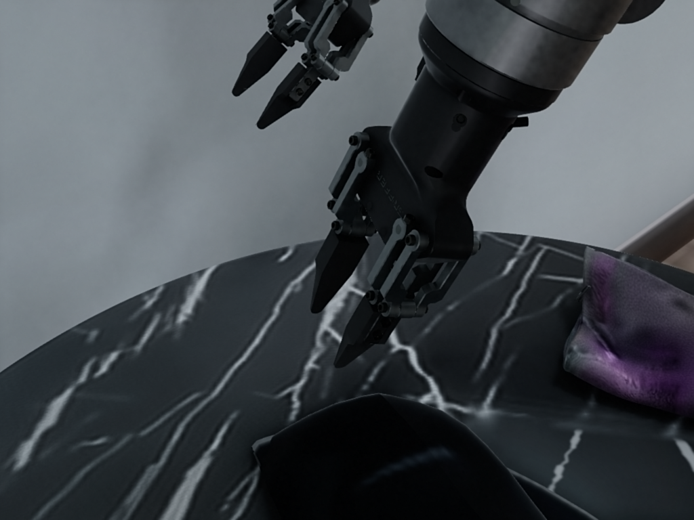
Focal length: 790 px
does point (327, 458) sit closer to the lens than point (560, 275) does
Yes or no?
yes
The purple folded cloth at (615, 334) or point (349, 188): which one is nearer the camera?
point (349, 188)
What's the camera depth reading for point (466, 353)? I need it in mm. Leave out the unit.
619
